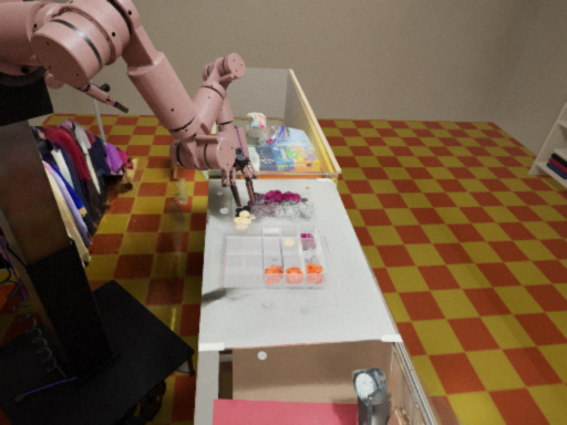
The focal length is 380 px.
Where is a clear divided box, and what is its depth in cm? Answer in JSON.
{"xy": [240, 261], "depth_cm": 91.0}
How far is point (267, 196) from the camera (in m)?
1.140
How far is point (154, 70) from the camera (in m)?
0.638
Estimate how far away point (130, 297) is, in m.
1.687
